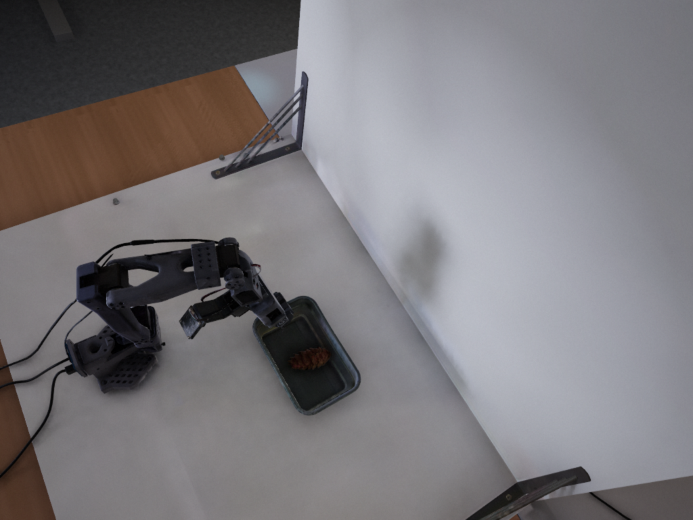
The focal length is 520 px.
What's the camera's distance to the pine cone at [300, 361]? In cm, please.
80.9
Am I right that the spot at [556, 1] is closer to the camera than the spot at [294, 152], or not? (yes/no)
yes
Tell me how far into the scene the spot at [170, 414] sits, measured from the camera. In cm, please.
78.5
Am I right that the spot at [189, 164] is closer to the camera than the spot at [34, 456], or not? (yes/no)
no
Please tell me the depth of the spot at [666, 511] as seen from the camera. In cm, please.
83.8
